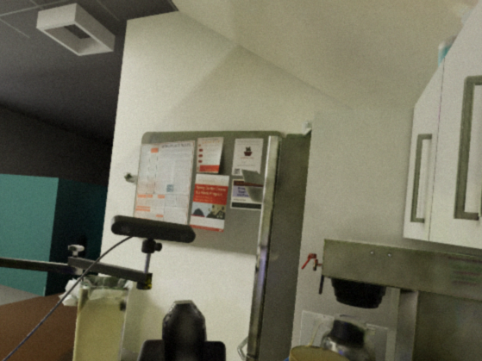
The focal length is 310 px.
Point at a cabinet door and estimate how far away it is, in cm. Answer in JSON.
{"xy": [426, 117], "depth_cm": 88.9}
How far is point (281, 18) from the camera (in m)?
1.59
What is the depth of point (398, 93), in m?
1.50
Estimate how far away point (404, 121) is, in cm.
108.7
